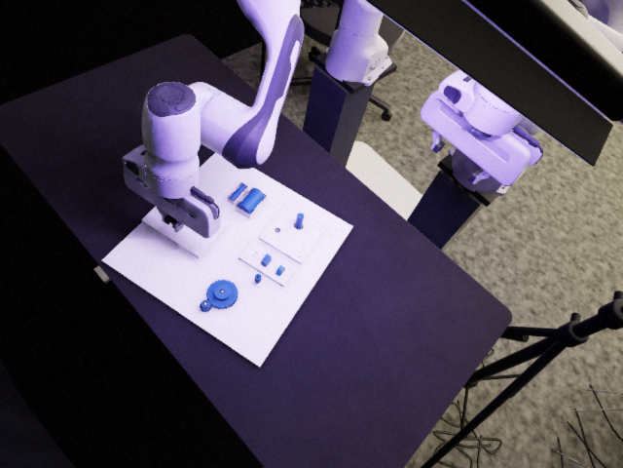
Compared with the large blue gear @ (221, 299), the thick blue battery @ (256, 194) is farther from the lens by 0.4 feet.
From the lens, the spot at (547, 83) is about 1.3 feet away.
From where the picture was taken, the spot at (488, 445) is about 4.9 feet away.
